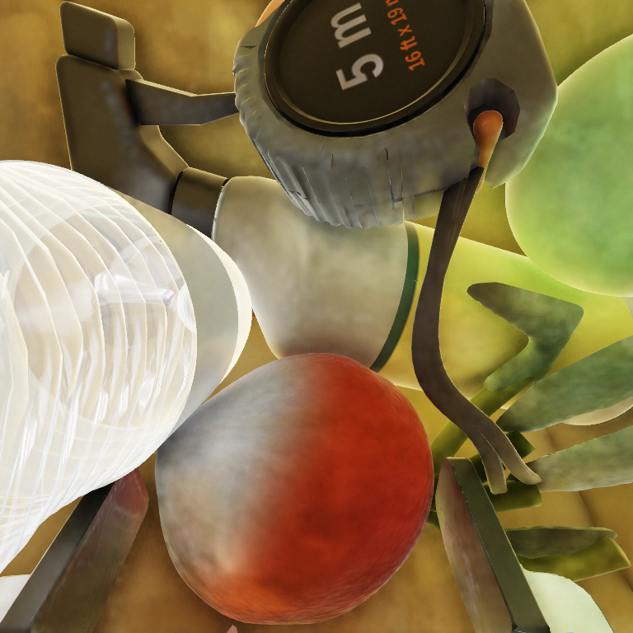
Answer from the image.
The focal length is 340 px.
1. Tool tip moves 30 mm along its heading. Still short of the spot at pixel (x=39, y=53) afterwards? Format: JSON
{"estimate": true}
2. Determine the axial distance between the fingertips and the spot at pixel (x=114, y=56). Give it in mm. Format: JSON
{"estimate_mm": 44}
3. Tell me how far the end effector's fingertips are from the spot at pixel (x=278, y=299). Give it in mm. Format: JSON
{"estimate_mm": 47}
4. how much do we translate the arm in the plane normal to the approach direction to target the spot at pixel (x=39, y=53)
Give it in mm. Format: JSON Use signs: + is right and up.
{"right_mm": -76, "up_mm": 110}
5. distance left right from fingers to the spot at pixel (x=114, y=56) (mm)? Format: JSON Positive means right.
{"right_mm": -51}
